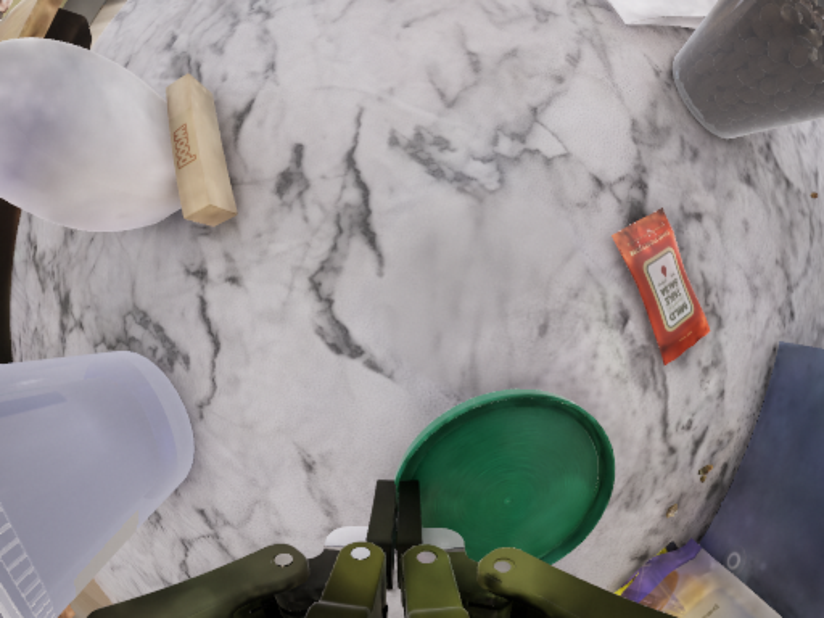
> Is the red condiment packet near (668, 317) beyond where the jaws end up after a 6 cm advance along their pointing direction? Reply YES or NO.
NO
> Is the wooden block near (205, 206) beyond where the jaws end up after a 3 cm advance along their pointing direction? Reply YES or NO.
NO
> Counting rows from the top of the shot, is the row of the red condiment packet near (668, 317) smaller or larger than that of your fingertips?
Smaller
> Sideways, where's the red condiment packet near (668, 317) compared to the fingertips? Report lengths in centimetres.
12.5 cm to the right
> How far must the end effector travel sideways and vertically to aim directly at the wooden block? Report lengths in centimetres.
8.0 cm to the left, 11.2 cm up
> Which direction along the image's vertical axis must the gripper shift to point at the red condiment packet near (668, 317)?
Up
